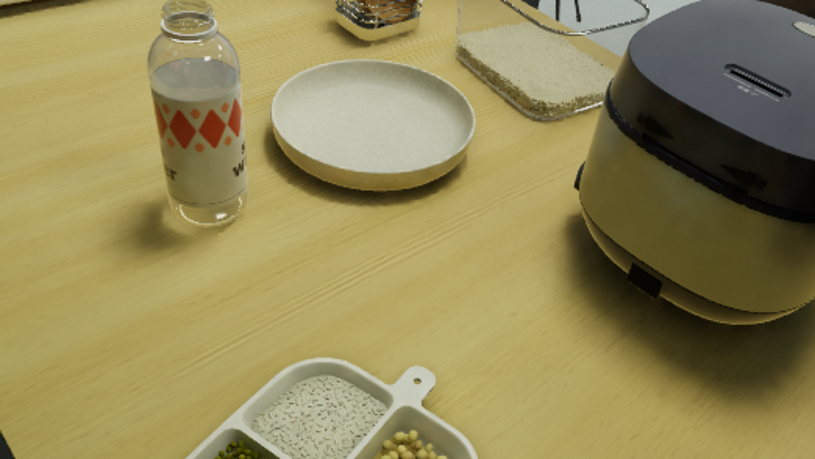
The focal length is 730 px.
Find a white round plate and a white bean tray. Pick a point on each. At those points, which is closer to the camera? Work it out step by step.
White round plate: at (383, 139), depth ≈ 76.3 cm
White bean tray: at (402, 411), depth ≈ 50.1 cm
Comparison: 50.1 < 76.3
Closer to the camera: white bean tray
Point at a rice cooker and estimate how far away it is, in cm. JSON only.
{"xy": [756, 220], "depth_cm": 52.9}
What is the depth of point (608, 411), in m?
0.55
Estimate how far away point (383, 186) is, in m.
0.69
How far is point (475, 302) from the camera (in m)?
0.62
